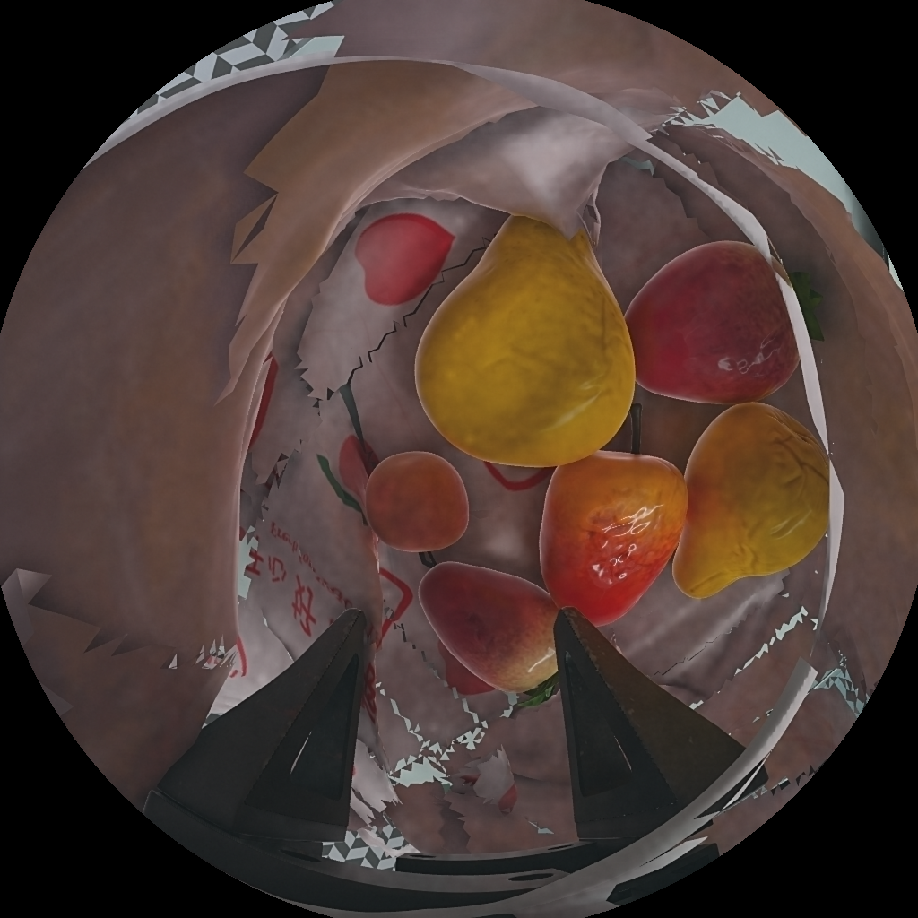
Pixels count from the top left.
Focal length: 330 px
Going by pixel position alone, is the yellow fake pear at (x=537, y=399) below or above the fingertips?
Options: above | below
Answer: above
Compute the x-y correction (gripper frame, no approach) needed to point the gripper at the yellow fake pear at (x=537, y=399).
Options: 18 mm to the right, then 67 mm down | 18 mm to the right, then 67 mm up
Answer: 18 mm to the right, then 67 mm up
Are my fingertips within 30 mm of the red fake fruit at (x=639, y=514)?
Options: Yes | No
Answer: No
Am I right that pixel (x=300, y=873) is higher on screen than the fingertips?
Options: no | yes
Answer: no
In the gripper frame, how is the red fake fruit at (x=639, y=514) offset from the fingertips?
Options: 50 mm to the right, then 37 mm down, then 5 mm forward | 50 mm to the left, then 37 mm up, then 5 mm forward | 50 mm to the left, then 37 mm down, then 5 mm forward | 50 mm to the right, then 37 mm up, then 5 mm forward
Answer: 50 mm to the right, then 37 mm up, then 5 mm forward
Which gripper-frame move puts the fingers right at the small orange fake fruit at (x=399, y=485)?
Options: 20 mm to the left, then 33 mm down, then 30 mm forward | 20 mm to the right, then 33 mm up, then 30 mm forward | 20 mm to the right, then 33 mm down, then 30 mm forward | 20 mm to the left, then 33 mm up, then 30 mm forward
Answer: 20 mm to the left, then 33 mm up, then 30 mm forward
